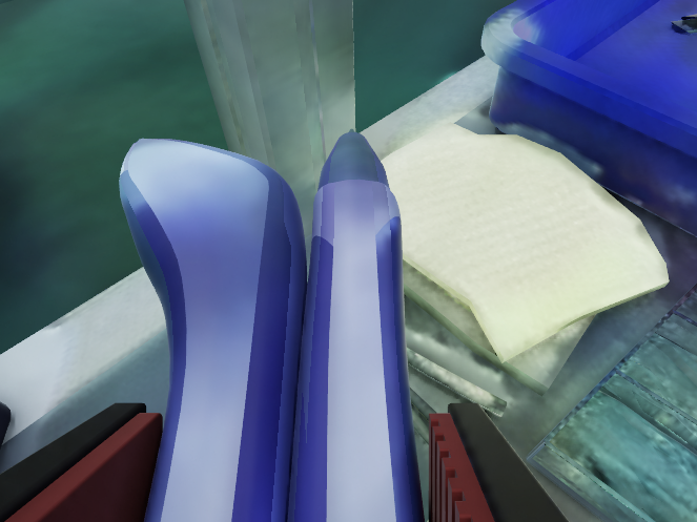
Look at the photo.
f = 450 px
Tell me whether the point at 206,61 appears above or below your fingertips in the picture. above
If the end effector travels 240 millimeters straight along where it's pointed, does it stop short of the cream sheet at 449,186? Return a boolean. false
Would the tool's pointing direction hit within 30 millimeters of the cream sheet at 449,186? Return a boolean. false
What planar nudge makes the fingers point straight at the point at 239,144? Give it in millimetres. left by 47 millimeters and up by 73 millimeters
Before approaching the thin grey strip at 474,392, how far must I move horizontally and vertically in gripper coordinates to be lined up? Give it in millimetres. right by 51 millimeters and down by 28 millimeters
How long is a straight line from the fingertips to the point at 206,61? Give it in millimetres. about 160 millimeters
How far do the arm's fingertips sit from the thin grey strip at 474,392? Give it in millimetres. about 126 millimeters
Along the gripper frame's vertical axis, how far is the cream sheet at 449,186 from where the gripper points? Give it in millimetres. up by 57 millimeters
